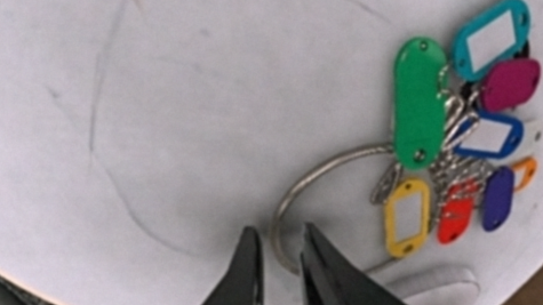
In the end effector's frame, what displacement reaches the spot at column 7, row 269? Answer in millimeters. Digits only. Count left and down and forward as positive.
+208, +76, +5
